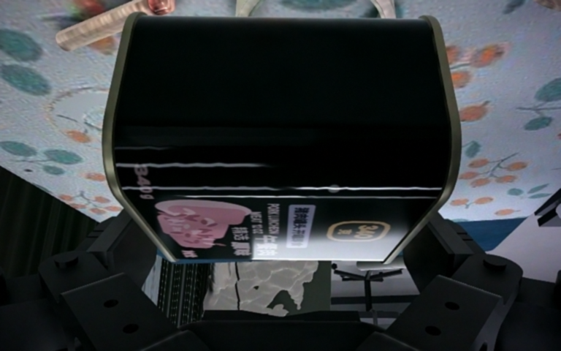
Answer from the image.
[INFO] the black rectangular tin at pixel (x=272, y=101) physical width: 0.084 m
